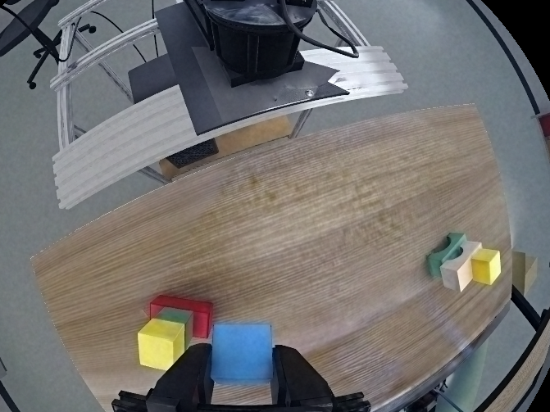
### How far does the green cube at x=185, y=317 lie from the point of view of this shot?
186 millimetres

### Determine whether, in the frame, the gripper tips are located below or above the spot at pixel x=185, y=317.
below

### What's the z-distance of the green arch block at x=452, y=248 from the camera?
201 millimetres

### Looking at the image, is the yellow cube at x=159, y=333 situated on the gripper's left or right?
left

